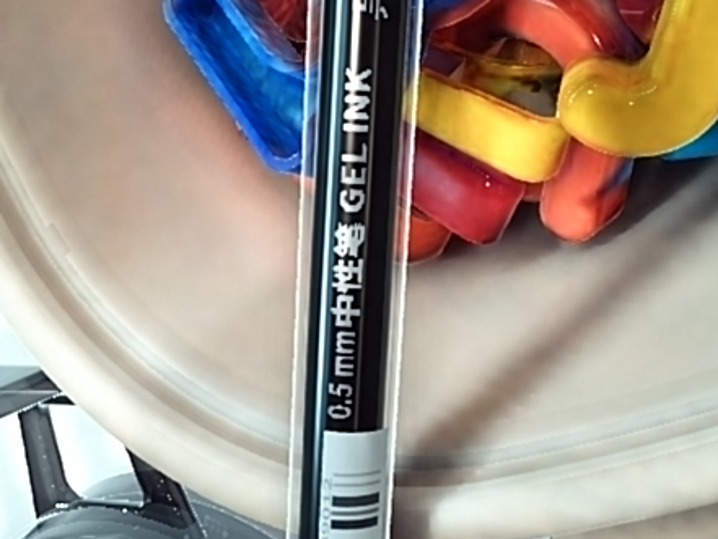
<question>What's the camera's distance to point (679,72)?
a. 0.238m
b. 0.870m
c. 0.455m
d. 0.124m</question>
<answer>d. 0.124m</answer>
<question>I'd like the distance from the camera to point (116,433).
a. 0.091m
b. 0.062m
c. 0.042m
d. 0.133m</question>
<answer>d. 0.133m</answer>
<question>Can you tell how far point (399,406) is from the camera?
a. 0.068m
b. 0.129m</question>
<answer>b. 0.129m</answer>
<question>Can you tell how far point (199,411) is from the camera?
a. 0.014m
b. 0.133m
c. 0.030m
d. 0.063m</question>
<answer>b. 0.133m</answer>
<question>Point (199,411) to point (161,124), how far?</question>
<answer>0.030m</answer>
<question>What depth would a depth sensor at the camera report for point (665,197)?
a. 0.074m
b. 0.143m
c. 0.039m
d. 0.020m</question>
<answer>b. 0.143m</answer>
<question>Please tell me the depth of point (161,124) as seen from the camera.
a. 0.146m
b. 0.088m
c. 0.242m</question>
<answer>a. 0.146m</answer>
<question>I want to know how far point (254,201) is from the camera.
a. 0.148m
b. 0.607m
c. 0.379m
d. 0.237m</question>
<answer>a. 0.148m</answer>
